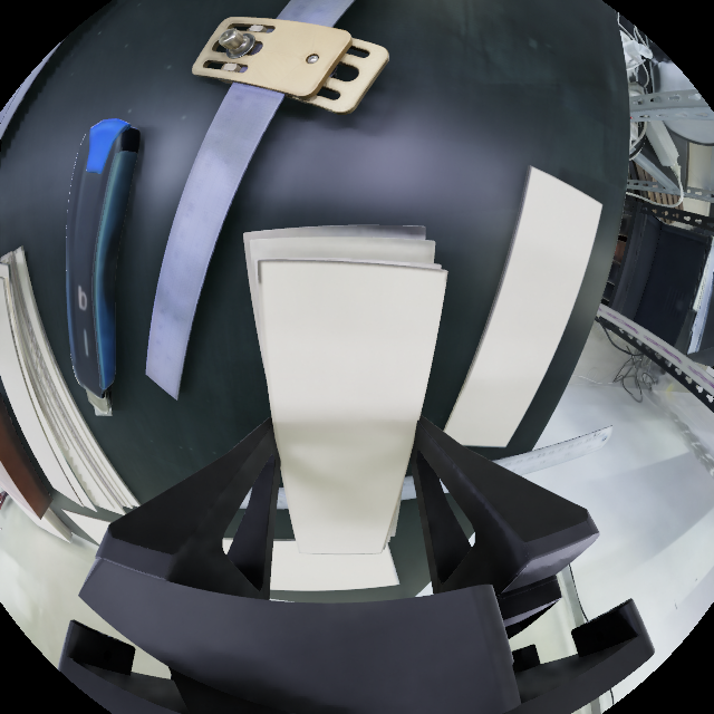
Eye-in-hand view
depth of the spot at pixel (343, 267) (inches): 3.0
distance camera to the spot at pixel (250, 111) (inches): 3.2
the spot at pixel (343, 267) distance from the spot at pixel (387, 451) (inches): 2.7
